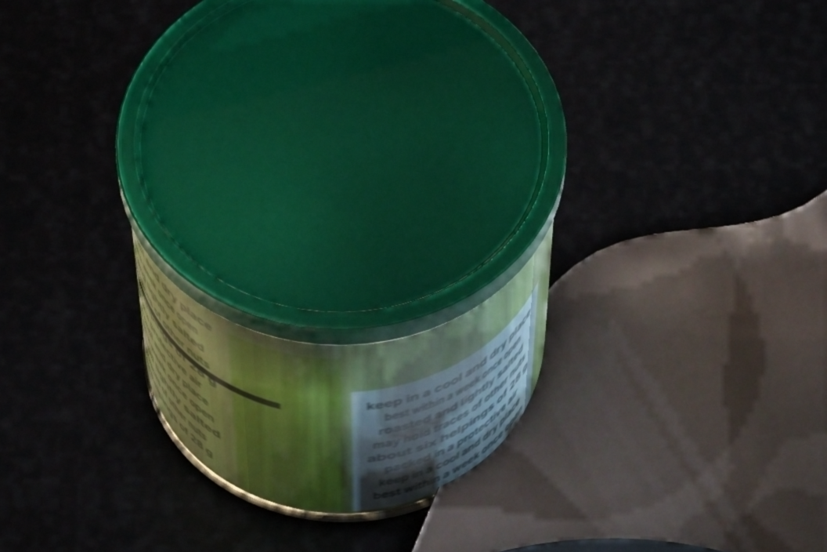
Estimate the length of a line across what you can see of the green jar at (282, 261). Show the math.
True span ≈ 8.0 cm
Edges: (135, 261), (550, 261)
Span in the image = 550 − 135 = 415 px
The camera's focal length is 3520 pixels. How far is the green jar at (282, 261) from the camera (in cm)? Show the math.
Distance from the camera = focal length × true span ÷ span in the image = 3520 × 8.0 ÷ 415 = 67.9 cm
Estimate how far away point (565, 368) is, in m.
0.725
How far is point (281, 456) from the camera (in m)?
0.695
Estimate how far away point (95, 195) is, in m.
0.758
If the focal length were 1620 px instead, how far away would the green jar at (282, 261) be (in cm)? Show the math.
Distance from the camera = focal length × true span ÷ span in the image = 1620 × 8.0 ÷ 415 = 31.2 cm
